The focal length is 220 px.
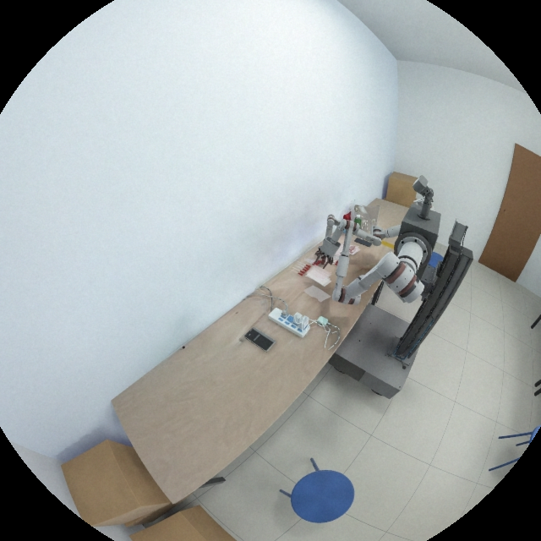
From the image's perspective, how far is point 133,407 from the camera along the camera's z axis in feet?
2.54

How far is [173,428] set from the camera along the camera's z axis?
71.2 centimetres

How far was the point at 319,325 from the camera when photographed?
1.11 metres

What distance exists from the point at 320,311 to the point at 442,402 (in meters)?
1.45

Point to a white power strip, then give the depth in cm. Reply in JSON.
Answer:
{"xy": [288, 319], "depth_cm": 112.8}

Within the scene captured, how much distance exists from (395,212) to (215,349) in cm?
228.4

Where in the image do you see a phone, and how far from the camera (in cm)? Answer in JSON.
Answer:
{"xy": [268, 342], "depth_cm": 105.1}

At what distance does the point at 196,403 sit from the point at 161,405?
18.6cm

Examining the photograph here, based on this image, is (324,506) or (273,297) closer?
(324,506)

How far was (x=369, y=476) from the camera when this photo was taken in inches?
34.50

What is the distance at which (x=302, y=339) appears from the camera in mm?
1060

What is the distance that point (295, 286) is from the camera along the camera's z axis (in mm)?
1366

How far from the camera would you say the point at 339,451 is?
107.6 centimetres

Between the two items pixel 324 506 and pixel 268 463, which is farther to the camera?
pixel 268 463

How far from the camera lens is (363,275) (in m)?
0.82

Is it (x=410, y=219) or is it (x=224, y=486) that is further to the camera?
(x=224, y=486)

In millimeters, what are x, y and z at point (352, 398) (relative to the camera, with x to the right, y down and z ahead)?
(641, 996, 1385)

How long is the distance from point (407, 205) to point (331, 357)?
2346mm

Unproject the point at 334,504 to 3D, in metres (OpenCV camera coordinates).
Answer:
(0.309, 1.132, 0.560)
